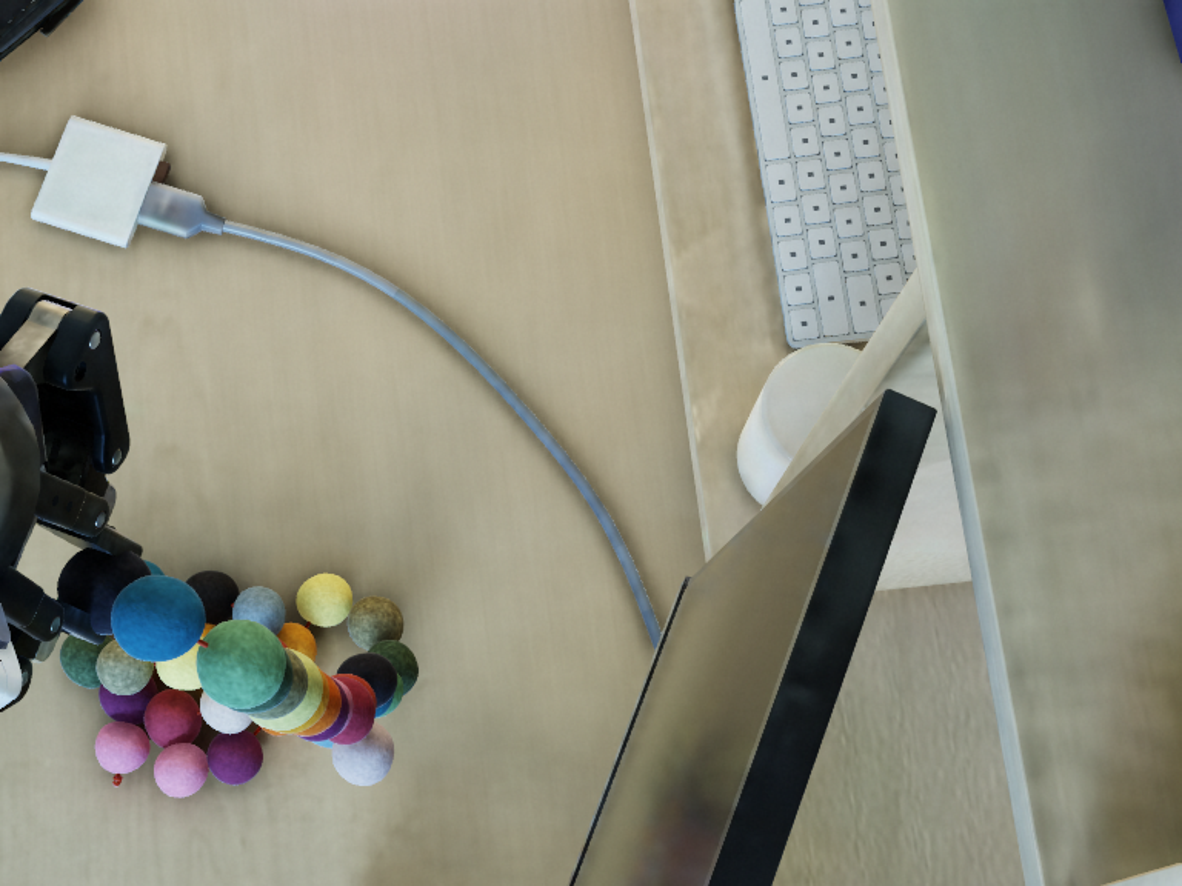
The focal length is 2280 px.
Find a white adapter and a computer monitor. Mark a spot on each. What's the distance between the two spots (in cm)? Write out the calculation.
White adapter: at (83, 173), depth ≈ 117.7 cm
Computer monitor: at (713, 660), depth ≈ 80.0 cm
Offset in the image plane ≈ 37.3 cm
Depth offset = 117.7 − 80.0 = 37.7 cm
Straight-line distance = √(offset in the image plane² + depth offset²) = √(37.3² + 37.7²) = 53.0 cm
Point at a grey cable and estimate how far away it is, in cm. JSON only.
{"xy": [176, 211], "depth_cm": 117.3}
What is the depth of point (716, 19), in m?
1.21
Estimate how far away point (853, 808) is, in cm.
110.6
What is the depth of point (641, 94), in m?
1.22
